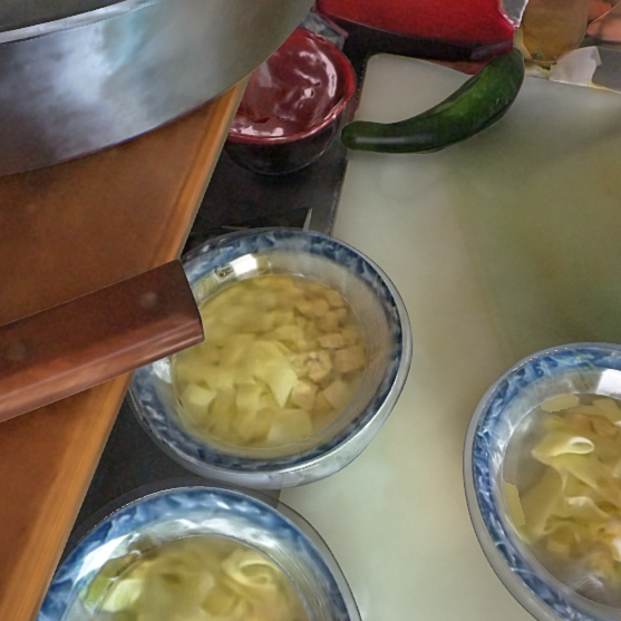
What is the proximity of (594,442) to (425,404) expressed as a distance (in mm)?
131

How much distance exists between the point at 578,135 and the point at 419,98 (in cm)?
17.9

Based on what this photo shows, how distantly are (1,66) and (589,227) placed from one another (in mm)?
577

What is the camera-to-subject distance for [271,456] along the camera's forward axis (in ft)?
1.50

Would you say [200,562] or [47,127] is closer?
[47,127]

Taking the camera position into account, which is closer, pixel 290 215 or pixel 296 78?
pixel 290 215

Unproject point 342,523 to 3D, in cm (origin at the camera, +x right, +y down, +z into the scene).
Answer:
(2.4, 15.8, 49.3)

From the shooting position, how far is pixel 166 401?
0.50 metres

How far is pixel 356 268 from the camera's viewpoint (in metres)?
0.54

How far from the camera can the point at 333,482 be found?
509 millimetres

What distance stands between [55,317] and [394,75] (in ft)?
2.09

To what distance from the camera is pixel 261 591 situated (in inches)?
16.41

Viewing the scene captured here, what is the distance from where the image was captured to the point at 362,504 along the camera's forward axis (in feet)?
1.64

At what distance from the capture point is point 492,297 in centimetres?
60.6

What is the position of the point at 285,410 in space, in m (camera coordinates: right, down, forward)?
(-0.018, 0.074, 0.488)

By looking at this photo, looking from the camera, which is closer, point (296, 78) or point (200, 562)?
point (200, 562)

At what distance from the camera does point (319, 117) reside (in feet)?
2.34
